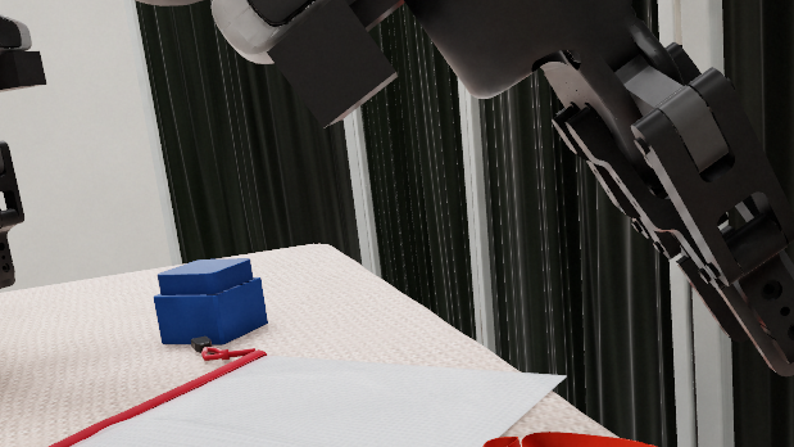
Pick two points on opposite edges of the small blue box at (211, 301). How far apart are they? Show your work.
Actual span ≈ 8.1 cm
Edges: (155, 311), (262, 293)
Span in the image = √((262 − 155)² + (311 − 293)²) = 109 px
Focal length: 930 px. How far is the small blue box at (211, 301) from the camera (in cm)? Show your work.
Distance from the camera = focal length × actual span / span in the image = 930 × 8.1 / 109 = 69.1 cm
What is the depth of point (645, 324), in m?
0.690
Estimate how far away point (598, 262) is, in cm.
75.6
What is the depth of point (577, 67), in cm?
26.6
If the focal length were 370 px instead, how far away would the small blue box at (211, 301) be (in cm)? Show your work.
Distance from the camera = focal length × actual span / span in the image = 370 × 8.1 / 109 = 27.5 cm
